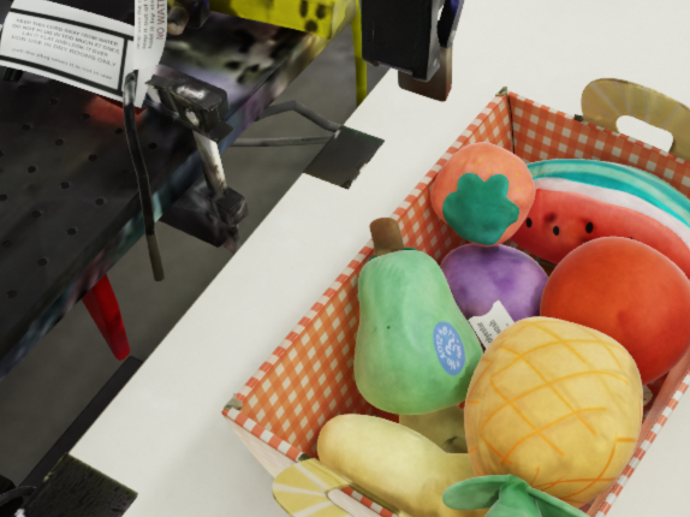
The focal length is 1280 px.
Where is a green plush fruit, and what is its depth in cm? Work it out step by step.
Location: (409, 301)
Opposite edges: (415, 414), (424, 253)
Size in pixels = sqrt((424 - 415)^2 + (414 - 253)^2) = 161 px
True size: about 7.9 cm
Depth = focal length * true size / size in pixels = 1280 * 7.9 / 161 = 62.8 cm
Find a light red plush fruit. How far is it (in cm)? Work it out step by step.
Location: (493, 185)
Opposite edges: (443, 166), (524, 220)
Size in pixels = sqrt((524 - 443)^2 + (220 - 166)^2) = 97 px
True size: about 5.2 cm
Depth = focal length * true size / size in pixels = 1280 * 5.2 / 97 = 68.6 cm
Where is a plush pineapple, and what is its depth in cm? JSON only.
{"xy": [539, 452], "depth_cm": 55.3}
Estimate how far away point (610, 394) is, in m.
0.57
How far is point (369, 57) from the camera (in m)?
0.47
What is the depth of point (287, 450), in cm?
59.3
